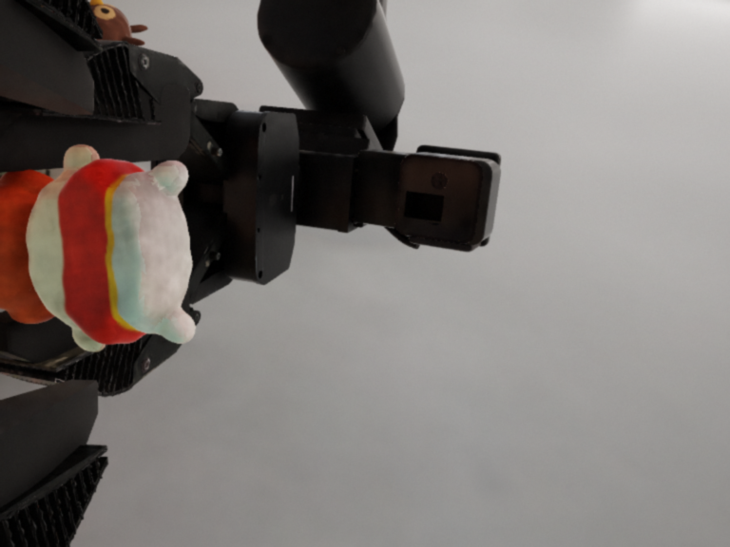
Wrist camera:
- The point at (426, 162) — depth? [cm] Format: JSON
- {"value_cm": 32.7}
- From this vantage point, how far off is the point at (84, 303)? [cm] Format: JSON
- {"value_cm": 16.3}
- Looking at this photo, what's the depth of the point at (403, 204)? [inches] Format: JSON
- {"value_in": 13.2}
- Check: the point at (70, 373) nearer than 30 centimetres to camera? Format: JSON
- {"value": true}
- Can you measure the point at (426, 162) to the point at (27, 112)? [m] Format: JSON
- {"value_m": 0.189}
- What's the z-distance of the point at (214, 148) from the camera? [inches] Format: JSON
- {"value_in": 10.9}
